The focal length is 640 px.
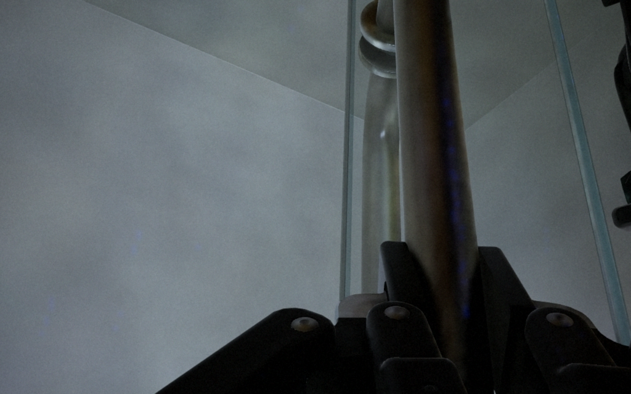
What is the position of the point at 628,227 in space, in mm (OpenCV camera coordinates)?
(336, 33, 688)

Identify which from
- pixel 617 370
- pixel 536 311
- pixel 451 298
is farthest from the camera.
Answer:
pixel 451 298

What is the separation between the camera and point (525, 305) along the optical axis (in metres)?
0.135

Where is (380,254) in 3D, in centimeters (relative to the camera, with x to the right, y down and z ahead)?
(1.7, 1.5, 16.6)

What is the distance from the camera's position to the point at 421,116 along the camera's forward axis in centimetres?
17.9

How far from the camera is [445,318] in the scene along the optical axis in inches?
5.76

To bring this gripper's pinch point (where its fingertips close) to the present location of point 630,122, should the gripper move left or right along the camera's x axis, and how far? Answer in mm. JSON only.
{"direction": "right", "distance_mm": 406}

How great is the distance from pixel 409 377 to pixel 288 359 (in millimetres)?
23

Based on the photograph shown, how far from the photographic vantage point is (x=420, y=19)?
7.85 inches

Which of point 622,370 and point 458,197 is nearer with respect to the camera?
point 622,370

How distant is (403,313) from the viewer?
125mm

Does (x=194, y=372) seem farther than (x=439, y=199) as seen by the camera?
No

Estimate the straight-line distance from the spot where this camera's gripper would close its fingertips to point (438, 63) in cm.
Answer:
6.3

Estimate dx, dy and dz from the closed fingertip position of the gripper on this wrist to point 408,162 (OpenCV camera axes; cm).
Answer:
(-0.7, -3.1, 0.3)

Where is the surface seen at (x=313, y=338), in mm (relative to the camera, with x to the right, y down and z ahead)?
(0, 26, 116)

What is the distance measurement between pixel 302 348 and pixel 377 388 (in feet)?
0.049

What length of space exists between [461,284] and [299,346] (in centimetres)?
5.3

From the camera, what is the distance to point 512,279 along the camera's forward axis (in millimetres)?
147

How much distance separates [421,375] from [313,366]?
24mm

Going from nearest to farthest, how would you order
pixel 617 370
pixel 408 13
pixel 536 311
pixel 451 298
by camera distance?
pixel 617 370, pixel 536 311, pixel 451 298, pixel 408 13

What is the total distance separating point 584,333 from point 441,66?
0.311 ft

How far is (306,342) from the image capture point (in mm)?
115

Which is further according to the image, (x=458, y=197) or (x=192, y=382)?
(x=458, y=197)

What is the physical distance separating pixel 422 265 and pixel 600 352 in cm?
5.0

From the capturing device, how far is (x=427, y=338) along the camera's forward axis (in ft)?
0.383

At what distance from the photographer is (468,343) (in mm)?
143

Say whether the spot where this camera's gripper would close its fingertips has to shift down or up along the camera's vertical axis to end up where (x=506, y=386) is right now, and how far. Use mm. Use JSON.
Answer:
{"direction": "down", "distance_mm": 20}
